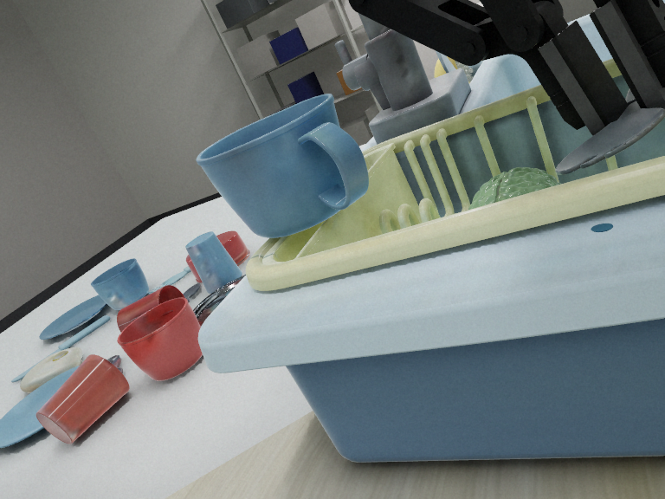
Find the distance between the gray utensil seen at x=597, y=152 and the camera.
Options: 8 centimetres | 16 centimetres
16 centimetres
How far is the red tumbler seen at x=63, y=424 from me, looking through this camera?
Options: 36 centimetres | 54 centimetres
36 centimetres
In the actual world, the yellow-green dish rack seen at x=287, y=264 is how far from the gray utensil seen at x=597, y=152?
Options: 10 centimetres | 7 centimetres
10 centimetres
